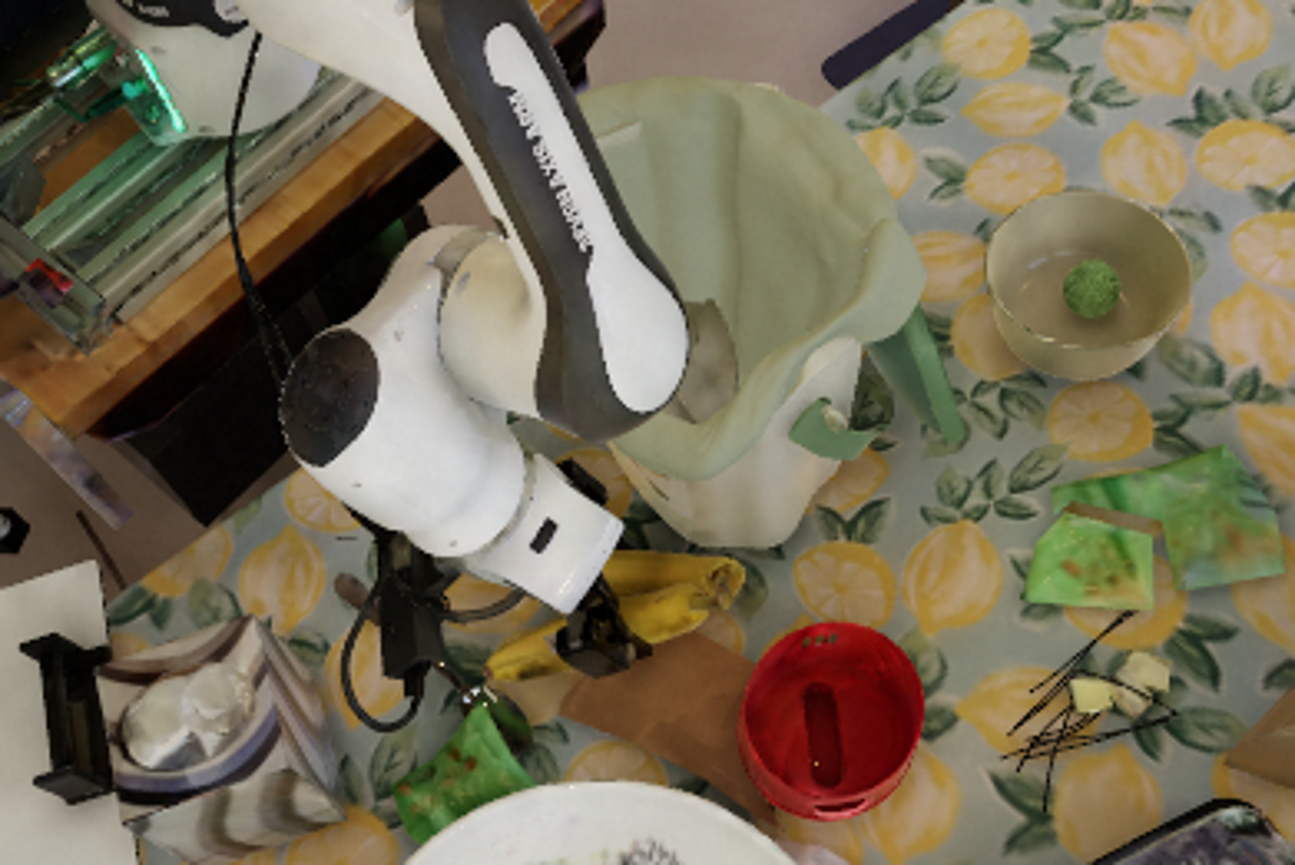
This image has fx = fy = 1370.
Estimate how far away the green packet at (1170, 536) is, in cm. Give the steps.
True size: about 9.2 cm
Opposite edges: (1154, 467), (1183, 589)
Size in pixels = sqrt((1183 - 1154)^2 + (589 - 467)^2) = 125 px
Distance = focal length * true size / size in pixels = 1370 * 9.2 / 125 = 100.8 cm
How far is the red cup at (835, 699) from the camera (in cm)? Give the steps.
True size: about 13.0 cm
Opposite edges: (802, 817), (857, 625)
Size in pixels = sqrt((857 - 802)^2 + (817 - 625)^2) = 200 px
Distance = focal length * true size / size in pixels = 1370 * 13.0 / 200 = 89.0 cm
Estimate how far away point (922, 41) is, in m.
1.210
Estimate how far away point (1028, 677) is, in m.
0.938
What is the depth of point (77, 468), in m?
1.160
